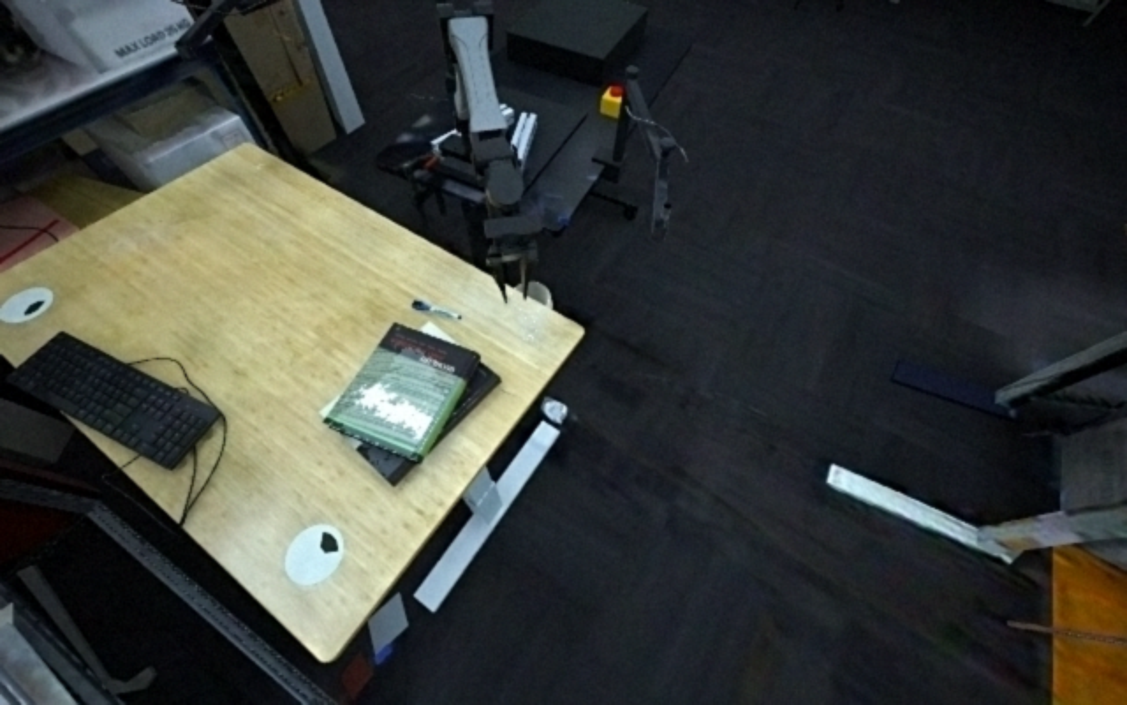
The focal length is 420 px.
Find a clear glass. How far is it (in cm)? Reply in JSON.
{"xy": [534, 321], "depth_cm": 85.2}
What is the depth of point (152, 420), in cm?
80.4
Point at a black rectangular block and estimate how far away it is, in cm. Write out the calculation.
Pixel: (574, 55)
Endpoints: (519, 19), (631, 50)
Size in the image = sqrt((631 - 519)^2 + (50 - 19)^2) = 116 px
True size: about 40.4 cm
Depth = focal length * true size / size in the image = 420 * 40.4 / 116 = 146.3 cm
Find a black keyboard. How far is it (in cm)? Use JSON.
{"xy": [66, 378], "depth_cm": 83.8}
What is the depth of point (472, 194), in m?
1.14
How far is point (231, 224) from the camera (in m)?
1.10
